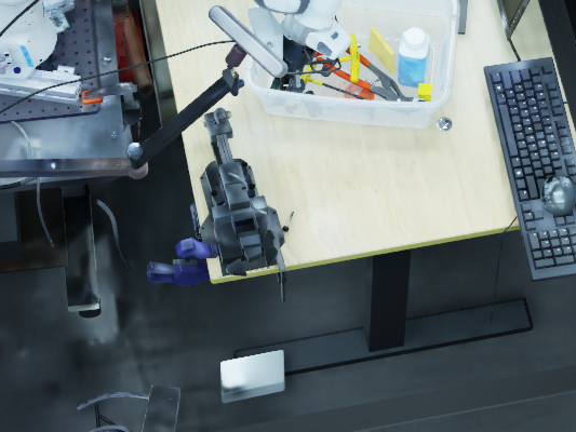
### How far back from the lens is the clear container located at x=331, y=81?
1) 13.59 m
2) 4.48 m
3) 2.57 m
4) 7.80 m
2)

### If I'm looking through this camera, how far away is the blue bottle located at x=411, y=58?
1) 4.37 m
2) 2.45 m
1)

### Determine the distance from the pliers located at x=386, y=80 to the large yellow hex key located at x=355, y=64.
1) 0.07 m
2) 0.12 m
1)

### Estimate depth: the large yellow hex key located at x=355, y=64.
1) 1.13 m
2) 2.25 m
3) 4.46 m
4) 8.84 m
3)

